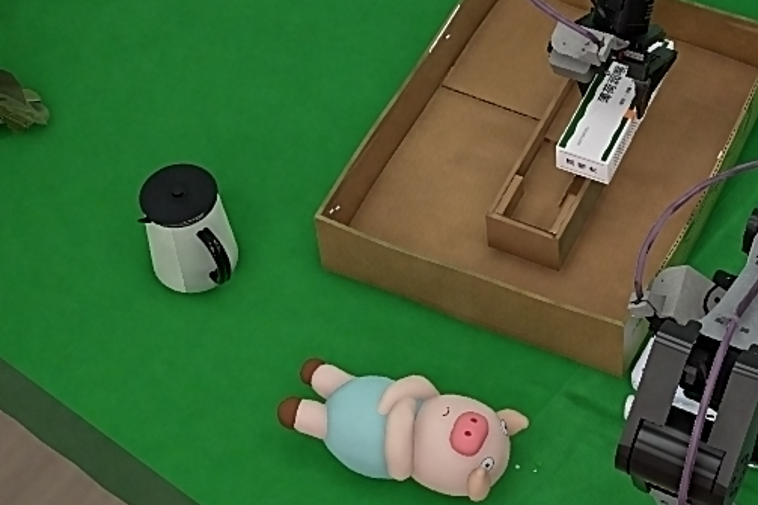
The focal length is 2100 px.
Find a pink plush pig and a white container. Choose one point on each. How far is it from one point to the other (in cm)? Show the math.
Pink plush pig: pixel (395, 433), depth ~ 194.9 cm
White container: pixel (205, 264), depth ~ 212.6 cm
Offset across the image ~ 25.6 cm
Depth offset = 212.6 - 194.9 = 17.7 cm
Total distance = sqrt(offset across the image**2 + depth offset**2) = sqrt(25.6**2 + 17.7**2) = 31.1 cm
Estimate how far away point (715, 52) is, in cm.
233.3
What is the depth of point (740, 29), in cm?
228.9
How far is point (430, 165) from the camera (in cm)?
224.3
